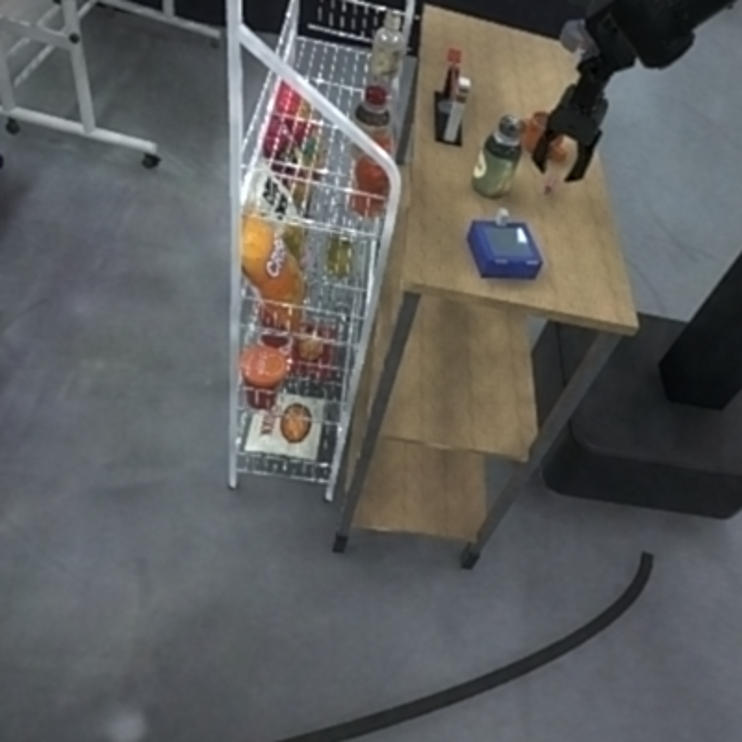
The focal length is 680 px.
**Could you tell me whether the bottle @ [490, 164] would fit into a gap 4.2 cm wide? (Y/N)**
N.

